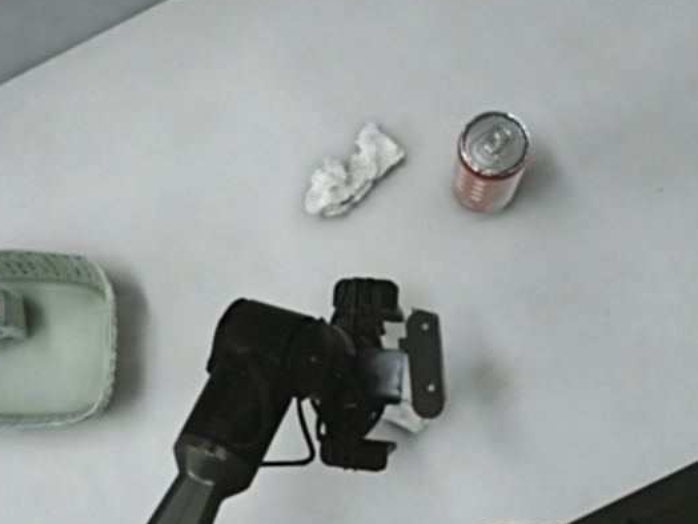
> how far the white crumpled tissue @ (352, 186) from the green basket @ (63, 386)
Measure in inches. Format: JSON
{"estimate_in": 12.8}
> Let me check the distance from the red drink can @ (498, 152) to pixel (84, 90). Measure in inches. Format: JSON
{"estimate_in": 16.6}
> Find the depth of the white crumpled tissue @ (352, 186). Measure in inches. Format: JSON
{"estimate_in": 44.4}
